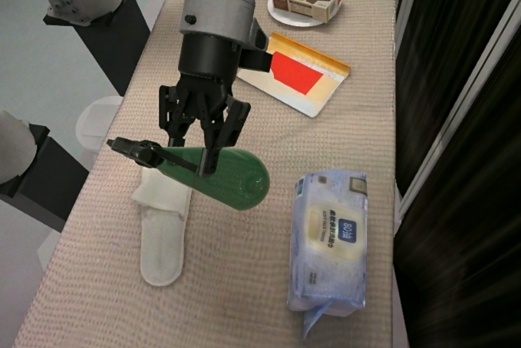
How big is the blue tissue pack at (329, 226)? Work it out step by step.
Actual size ~ 20.9 cm
Opposite edges: (325, 314), (332, 169)
Size in pixels = sqrt((332 - 325)**2 + (314 - 169)**2) = 145 px
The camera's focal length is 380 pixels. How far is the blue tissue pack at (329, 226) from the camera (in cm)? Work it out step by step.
Depth = focal length * actual size / size in pixels = 380 * 20.9 / 145 = 54.8 cm
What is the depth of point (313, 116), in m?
0.77
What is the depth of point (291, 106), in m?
0.79
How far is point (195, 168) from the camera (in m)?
0.41
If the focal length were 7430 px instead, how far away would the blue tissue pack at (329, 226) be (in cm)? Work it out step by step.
Depth = focal length * actual size / size in pixels = 7430 * 20.9 / 145 = 1070.9 cm
